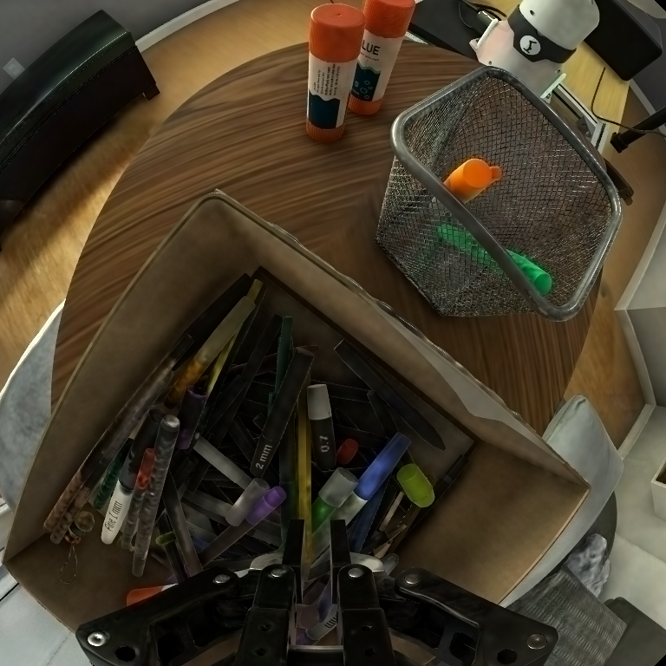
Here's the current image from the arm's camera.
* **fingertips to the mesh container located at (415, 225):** 196 mm
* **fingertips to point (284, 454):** 17 mm to the left; 34 mm up; 24 mm forward
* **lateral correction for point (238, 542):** 50 mm to the left
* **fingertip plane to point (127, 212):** 60 mm
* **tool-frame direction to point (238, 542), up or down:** down
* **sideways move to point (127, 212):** 139 mm to the left
